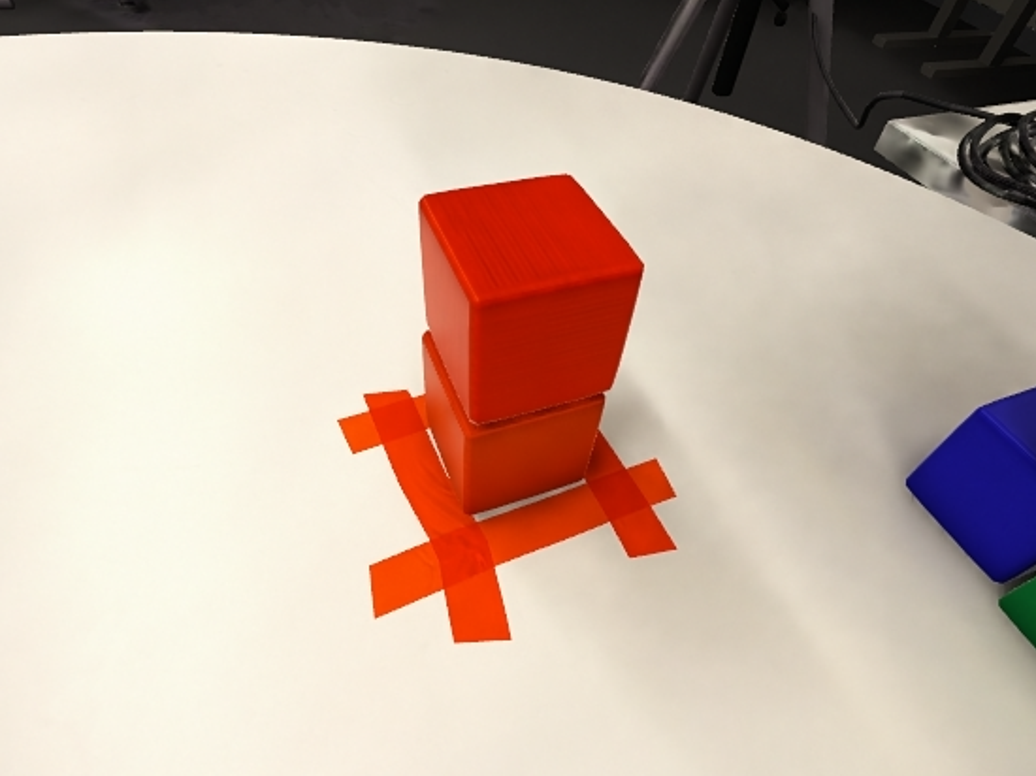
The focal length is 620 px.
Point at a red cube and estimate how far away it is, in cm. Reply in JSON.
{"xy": [558, 307], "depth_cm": 16.1}
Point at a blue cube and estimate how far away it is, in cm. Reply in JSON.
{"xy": [967, 481], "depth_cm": 22.3}
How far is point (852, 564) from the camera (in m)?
0.226
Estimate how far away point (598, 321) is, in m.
0.171
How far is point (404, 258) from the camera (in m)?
0.317
